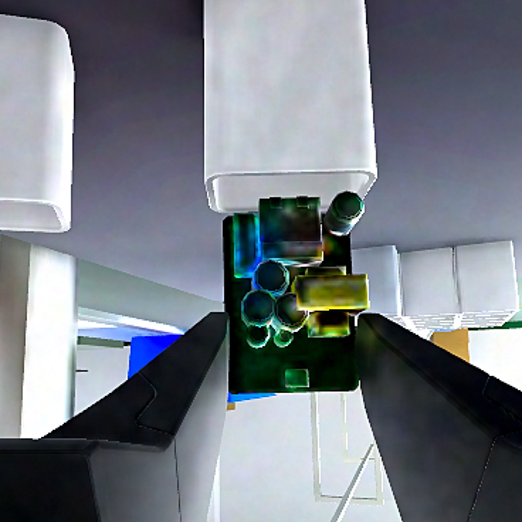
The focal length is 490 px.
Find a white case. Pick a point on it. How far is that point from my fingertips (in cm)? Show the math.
Where the fingertips would meet: at (287, 334), depth: about 11.0 cm
White case: at (265, 48), depth: about 10.4 cm
Ahead = object depth - fingertip depth = 10.4 - 11.0 = -0.6 cm
Right of the fingertips: about -0.5 cm
Down from the fingertips: about -6.1 cm
Straight-line distance = sqrt(ahead^2 + right^2 + down^2) = sqrt((-0.6)^2 + (-0.5)^2 + (-6.1)^2) = 6.1 cm
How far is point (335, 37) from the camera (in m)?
0.104
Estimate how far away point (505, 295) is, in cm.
32.6
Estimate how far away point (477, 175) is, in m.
0.220
